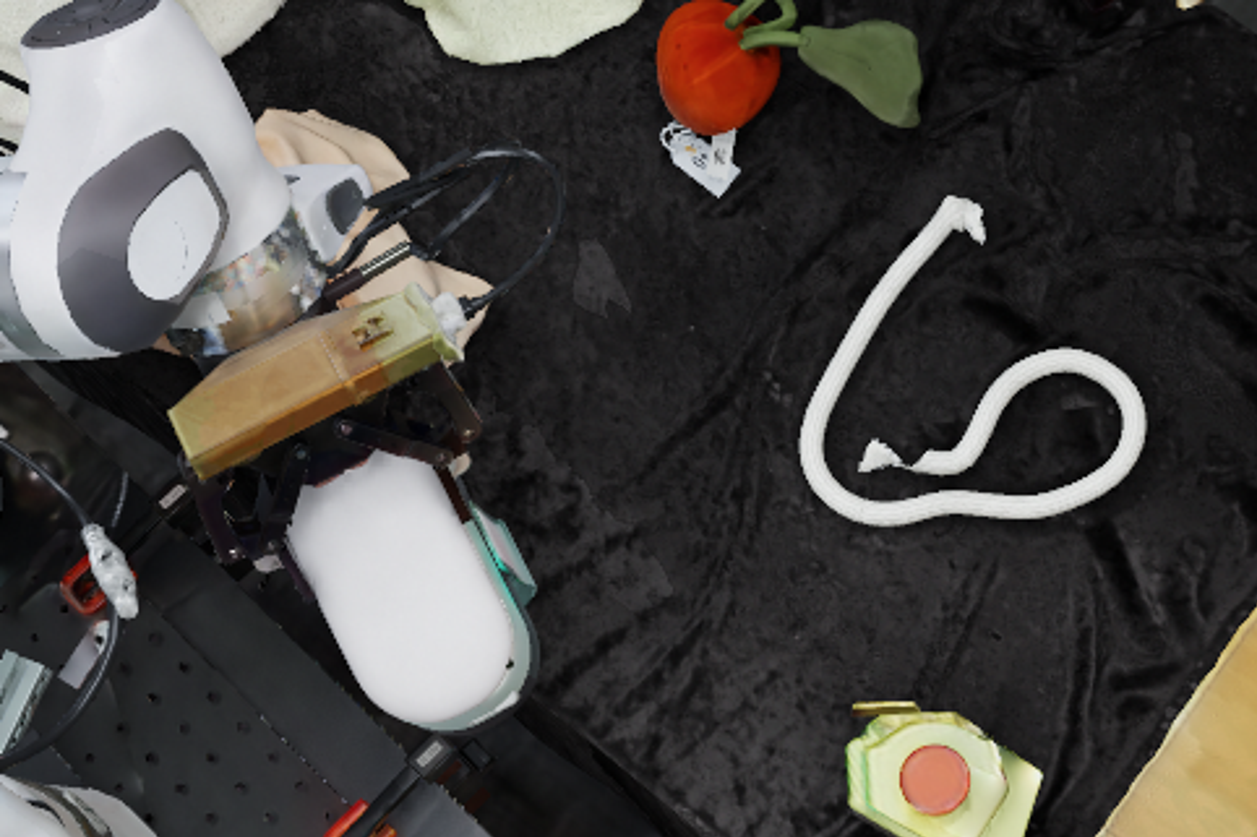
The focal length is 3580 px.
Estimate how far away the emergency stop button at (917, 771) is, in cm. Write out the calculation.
Real size ≈ 11.3 cm
Opposite edges: (857, 735), (1024, 835)
Size in the image = √((1024 - 857)² + (835 - 735)²) = 195 px
Distance = focal length · real size / size in the image = 3580 · 11.3 / 195 = 207.5 cm
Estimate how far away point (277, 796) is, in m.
2.12
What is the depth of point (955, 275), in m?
2.19
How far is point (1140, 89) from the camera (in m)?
2.21
